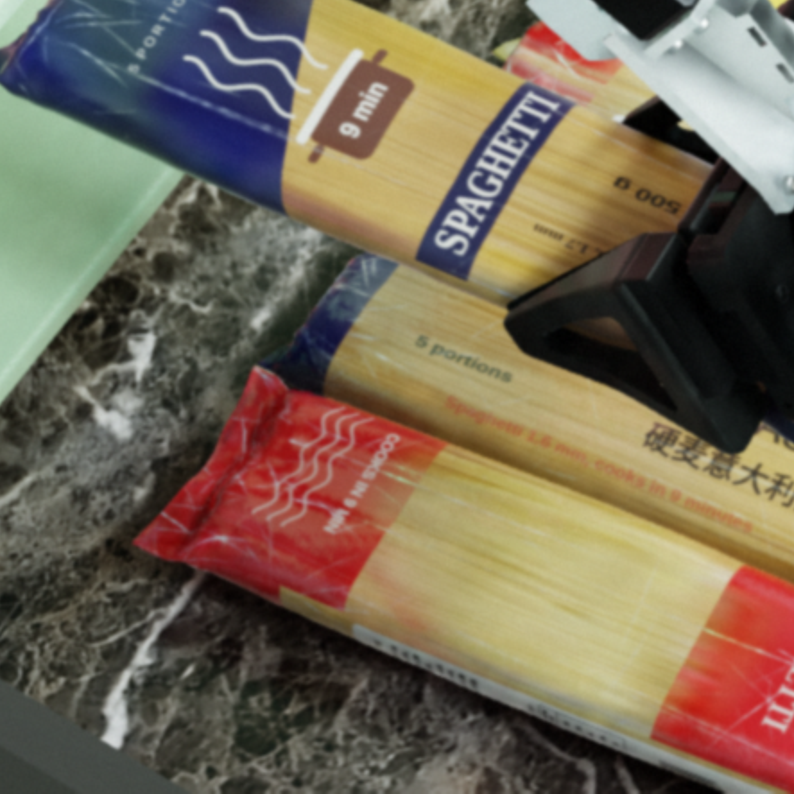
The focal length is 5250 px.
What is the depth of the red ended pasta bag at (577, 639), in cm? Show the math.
True span: about 7.2 cm
Edges: (545, 720), (629, 512)
Span in pixels = sqrt((629 - 545)^2 + (720 - 512)^2) = 224 px
Distance = focal length * true span / span in pixels = 5250 * 7.2 / 224 = 168.8 cm
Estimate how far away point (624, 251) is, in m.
1.42
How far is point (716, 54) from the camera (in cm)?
140.6
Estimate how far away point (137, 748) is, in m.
1.62
